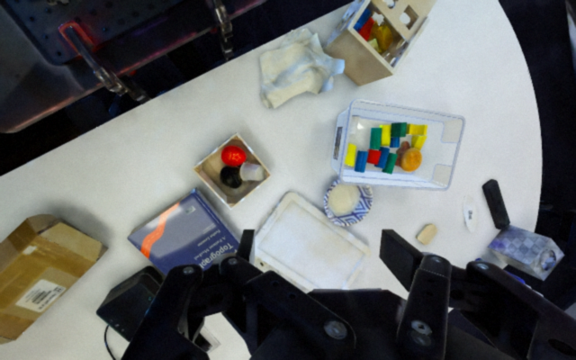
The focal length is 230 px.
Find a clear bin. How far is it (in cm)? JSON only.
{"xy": [433, 173], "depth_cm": 66.8}
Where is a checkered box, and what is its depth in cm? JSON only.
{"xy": [524, 243], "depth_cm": 79.8}
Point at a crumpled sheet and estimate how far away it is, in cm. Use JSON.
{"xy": [289, 75], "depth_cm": 55.8}
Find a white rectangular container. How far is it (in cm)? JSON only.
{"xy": [305, 232], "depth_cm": 65.6}
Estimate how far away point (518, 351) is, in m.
0.088
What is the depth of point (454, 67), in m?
0.691
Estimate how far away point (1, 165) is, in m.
0.701
